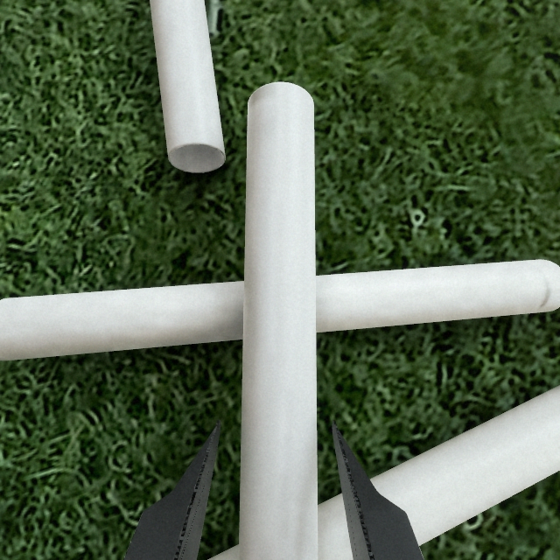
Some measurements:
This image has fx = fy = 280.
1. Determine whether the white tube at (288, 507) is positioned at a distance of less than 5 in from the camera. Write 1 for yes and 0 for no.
1
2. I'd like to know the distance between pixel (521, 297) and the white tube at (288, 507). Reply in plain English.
As the crow flies, pixel (521, 297) to the white tube at (288, 507) is 5.7 in.
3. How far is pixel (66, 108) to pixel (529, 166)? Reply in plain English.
Taking depth into account, pixel (66, 108) and pixel (529, 166) are 11.4 in apart.
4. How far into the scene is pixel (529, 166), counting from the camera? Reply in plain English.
From the viewpoint of this photo, pixel (529, 166) is 7.1 in away.
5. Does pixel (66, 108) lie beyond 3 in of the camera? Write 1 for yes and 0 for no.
1
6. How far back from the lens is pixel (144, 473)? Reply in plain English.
From the viewpoint of this photo, pixel (144, 473) is 5.7 in away.
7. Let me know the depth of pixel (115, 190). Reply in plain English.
Pixel (115, 190) is at a depth of 6.2 in.
